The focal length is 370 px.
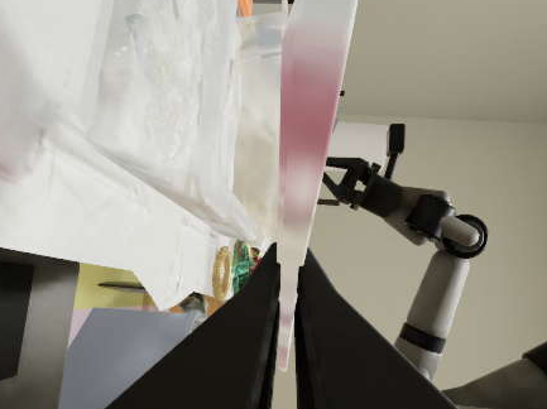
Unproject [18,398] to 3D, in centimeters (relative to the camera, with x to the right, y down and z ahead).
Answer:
(-34.6, 26.7, 49.4)

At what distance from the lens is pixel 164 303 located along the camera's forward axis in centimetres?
43.2

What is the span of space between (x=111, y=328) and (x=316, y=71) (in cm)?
103.7

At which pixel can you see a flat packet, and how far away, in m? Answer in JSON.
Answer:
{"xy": [302, 153], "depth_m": 0.072}

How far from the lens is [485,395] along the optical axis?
1.630ft

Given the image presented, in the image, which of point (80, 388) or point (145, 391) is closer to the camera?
point (145, 391)

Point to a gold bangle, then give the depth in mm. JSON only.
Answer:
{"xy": [224, 253], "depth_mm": 667}

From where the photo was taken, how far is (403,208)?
548mm

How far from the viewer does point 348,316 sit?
68 mm

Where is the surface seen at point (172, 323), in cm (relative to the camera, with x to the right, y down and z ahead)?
(-26.1, 31.6, 95.0)

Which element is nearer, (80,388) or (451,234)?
(451,234)

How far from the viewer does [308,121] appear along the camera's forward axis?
0.223 ft

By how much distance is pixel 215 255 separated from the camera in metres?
0.66

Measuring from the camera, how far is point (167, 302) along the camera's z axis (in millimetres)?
439

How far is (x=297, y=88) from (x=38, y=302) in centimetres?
59.9

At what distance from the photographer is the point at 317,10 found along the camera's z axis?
65mm

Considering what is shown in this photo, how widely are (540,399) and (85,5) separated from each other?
67.0cm

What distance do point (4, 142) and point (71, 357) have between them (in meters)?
0.86
